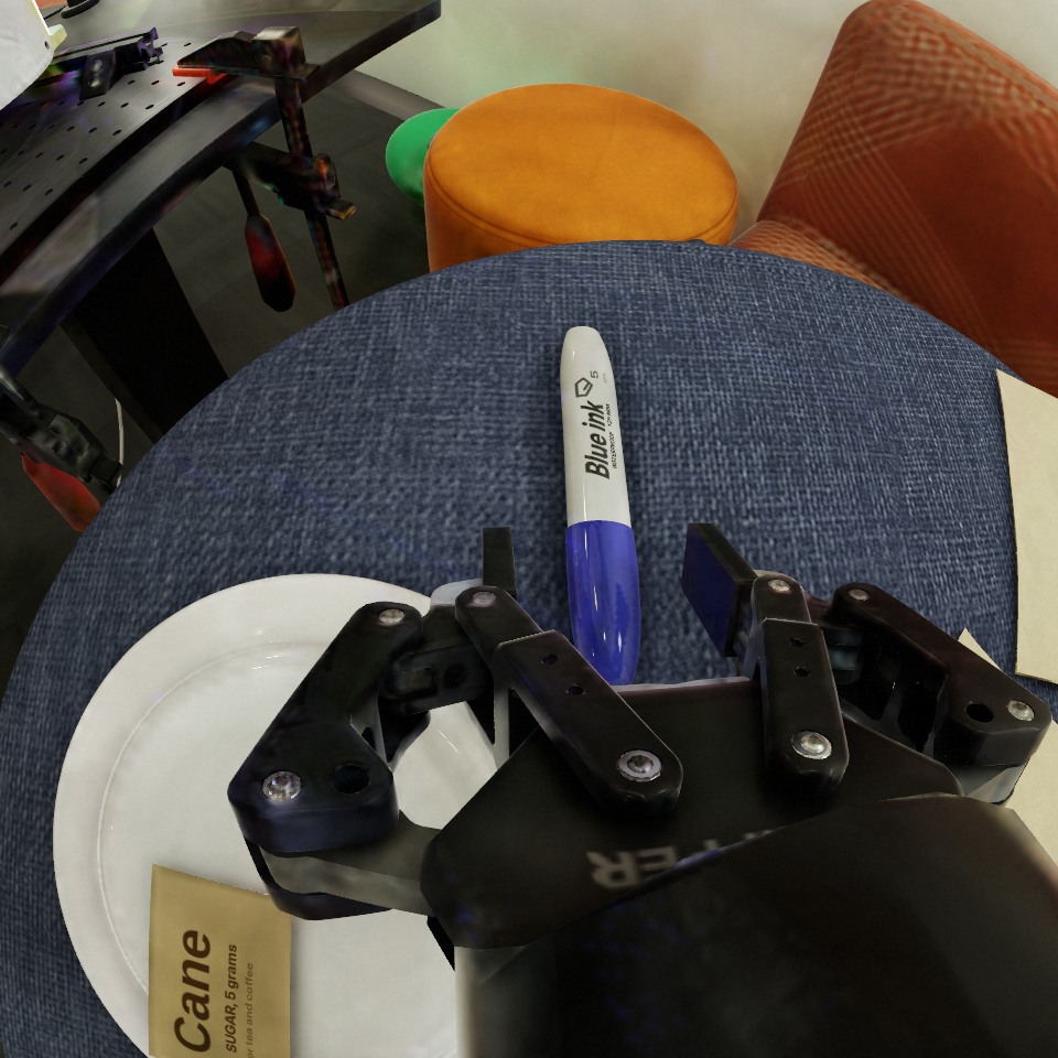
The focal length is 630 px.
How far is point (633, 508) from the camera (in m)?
0.217
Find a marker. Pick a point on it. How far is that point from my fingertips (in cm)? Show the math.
Where the fingertips would meet: pixel (597, 553), depth ~ 17.8 cm
Marker: pixel (586, 370), depth ~ 21.9 cm
Forward = object depth - fingertip depth = 21.9 - 17.8 = 4.1 cm
Right of the fingertips ~ 0.1 cm
Down from the fingertips ~ -6.4 cm
Total distance = sqrt(forward**2 + right**2 + down**2) = sqrt(4.1**2 + 0.1**2 + (-6.4)**2) = 7.6 cm
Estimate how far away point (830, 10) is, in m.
0.610
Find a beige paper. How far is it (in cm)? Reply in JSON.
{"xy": [1057, 501], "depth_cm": 23.1}
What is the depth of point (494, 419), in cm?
22.9
